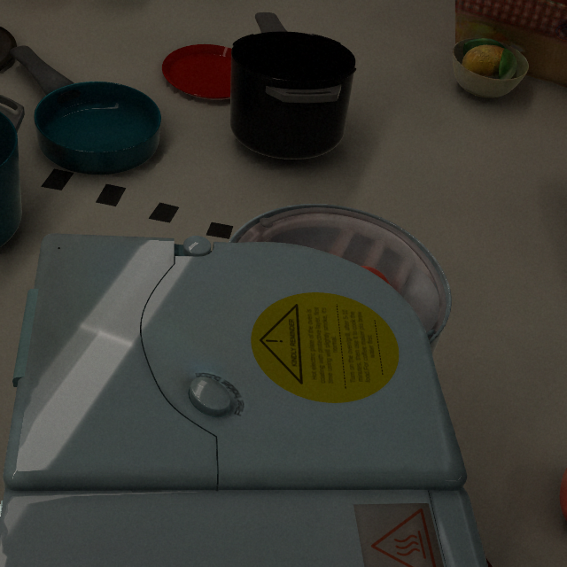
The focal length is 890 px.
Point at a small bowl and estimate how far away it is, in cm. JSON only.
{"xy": [483, 85], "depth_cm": 92.0}
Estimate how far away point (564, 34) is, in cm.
93.0
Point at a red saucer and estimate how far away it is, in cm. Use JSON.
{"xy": [185, 70], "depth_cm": 91.5}
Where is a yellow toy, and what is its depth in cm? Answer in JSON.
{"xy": [500, 58], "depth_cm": 92.3}
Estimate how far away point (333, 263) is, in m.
0.43
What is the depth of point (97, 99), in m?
0.84
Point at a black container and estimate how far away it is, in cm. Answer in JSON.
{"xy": [290, 117], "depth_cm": 77.1}
